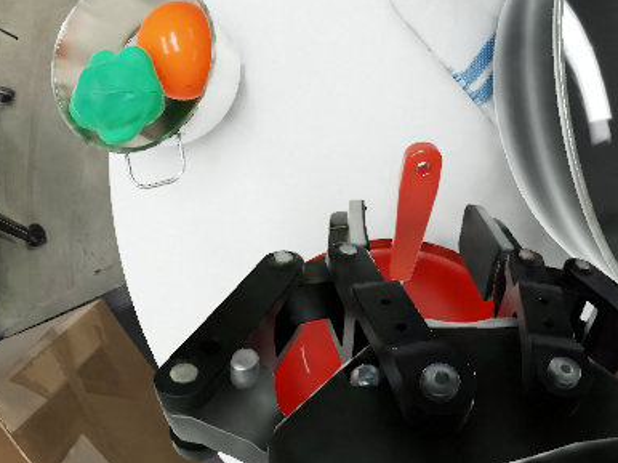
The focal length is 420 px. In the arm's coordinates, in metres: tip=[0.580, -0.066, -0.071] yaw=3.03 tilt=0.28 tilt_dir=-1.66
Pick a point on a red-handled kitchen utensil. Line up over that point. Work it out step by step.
Red-handled kitchen utensil: pixel (410, 204)
Spot straight below the gripper: (406, 216)
Offset right in the picture ≈ 0.000 m
Offset up in the picture ≈ 0.006 m
Picture right, in the arm's axes = (cos(yaw), sin(yaw)) = (cos(3.03), sin(3.03)) = (-0.994, 0.111)
Picture up, in the arm's axes = (-sin(yaw), cos(yaw)) = (-0.111, -0.994)
Move = offset right × picture right + offset up × picture up = 0.000 × (-0.994, 0.111) + 0.006 × (-0.111, -0.994) = (-0.001, -0.006) m
Target = tip + move = (0.580, -0.066) + (-0.001, -0.006) = (0.579, -0.072) m
Length of the move = √((-0.001)² + (-0.006)²) = 0.006 m
Lined up already (within 0.02 m)? 0.006 < 0.02, so yes
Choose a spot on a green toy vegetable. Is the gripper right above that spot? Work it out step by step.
Green toy vegetable: pixel (104, 96)
Spot straight below the gripper: (406, 216)
Offset right in the picture ≈ -0.139 m
Offset up in the picture ≈ 0.048 m
Picture right, in the arm's axes = (cos(yaw), sin(yaw)) = (cos(3.03), sin(3.03)) = (-0.994, 0.111)
Picture up, in the arm's axes = (-sin(yaw), cos(yaw)) = (-0.111, -0.994)
Move = offset right × picture right + offset up × picture up = -0.139 × (-0.994, 0.111) + 0.048 × (-0.111, -0.994) = (0.133, -0.063) m
Target = tip + move = (0.580, -0.066) + (0.133, -0.063) = (0.713, -0.129) m
Length of the move = √(0.133² + (-0.063)²) = 0.147 m
Lined up (within 0.02 m)? 0.147 ≥ 0.02, so no
